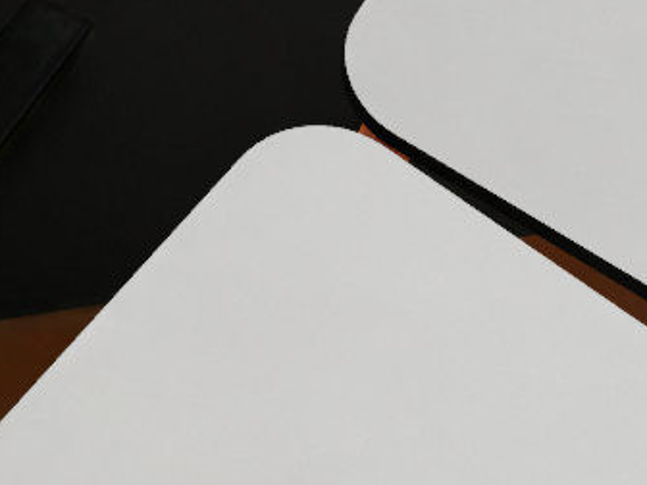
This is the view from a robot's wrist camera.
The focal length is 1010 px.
Q1. Range to pixel x=499, y=66?
A1. 16 inches

Q2. Given pixel x=551, y=106 and pixel x=95, y=470, return the one closer to the camera.
A2. pixel x=95, y=470

Q3. the camera and pixel x=143, y=112 more than 90 inches apart?
A3. no

Q4. Can you tell me which is farther away, pixel x=511, y=229 or pixel x=638, y=91?
A4. pixel x=511, y=229

Q5. Distance of pixel x=463, y=139 from the lens?
A5. 16 inches

Q6. I'd like to know the distance between pixel x=143, y=112 and pixel x=638, y=91.
A6. 29 inches

